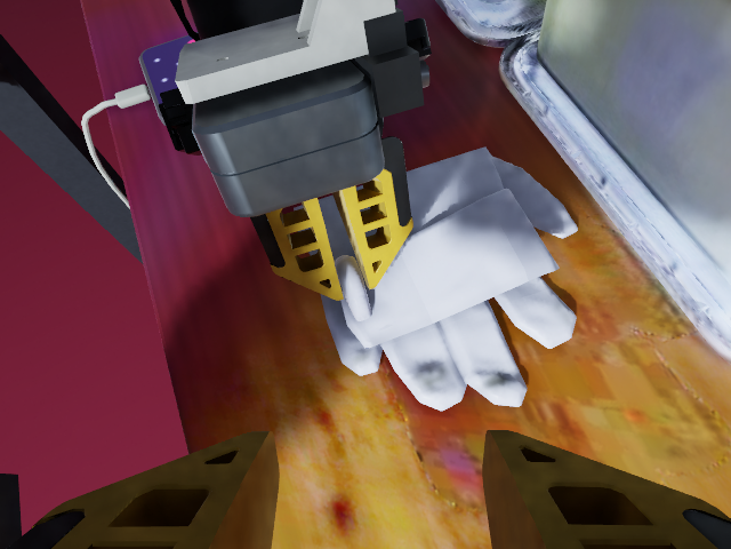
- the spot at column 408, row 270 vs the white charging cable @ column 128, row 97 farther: the white charging cable @ column 128, row 97
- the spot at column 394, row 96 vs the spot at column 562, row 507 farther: the spot at column 394, row 96
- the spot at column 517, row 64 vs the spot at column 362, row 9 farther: the spot at column 517, row 64
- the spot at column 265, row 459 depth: 8.4 cm
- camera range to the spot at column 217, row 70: 10.0 cm
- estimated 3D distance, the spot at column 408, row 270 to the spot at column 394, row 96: 12.0 cm
